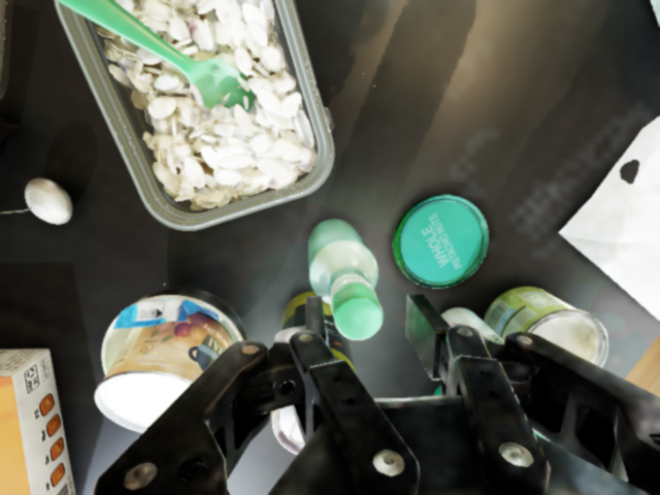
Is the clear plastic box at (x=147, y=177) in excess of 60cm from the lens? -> No.
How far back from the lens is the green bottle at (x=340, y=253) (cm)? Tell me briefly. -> I'd estimate 22.7cm.
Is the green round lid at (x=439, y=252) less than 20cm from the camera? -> No.
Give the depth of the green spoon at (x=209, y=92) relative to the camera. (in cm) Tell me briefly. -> Its depth is about 26.3cm.
